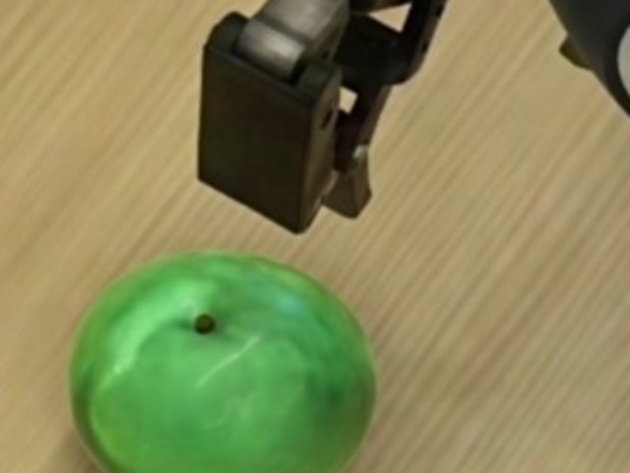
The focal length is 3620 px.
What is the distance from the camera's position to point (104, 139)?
3.492 ft

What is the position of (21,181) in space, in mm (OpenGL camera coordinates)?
(-86, 16, -1058)

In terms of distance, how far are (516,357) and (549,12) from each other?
0.367ft

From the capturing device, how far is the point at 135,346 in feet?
3.137

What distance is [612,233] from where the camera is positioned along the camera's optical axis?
1.053 metres

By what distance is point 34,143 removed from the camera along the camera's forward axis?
1064 mm

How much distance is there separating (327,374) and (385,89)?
0.651ft

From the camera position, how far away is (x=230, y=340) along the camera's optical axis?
954 mm

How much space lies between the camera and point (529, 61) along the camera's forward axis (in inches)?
42.34

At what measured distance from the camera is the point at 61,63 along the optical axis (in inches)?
42.29

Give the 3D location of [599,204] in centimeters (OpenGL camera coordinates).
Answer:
(8.3, 0.9, -105.7)

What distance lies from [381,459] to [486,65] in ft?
0.421

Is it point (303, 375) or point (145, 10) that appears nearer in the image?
point (303, 375)

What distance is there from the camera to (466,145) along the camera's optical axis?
106.4 centimetres

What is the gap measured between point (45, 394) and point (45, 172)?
7.0cm

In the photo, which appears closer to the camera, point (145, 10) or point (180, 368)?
point (180, 368)
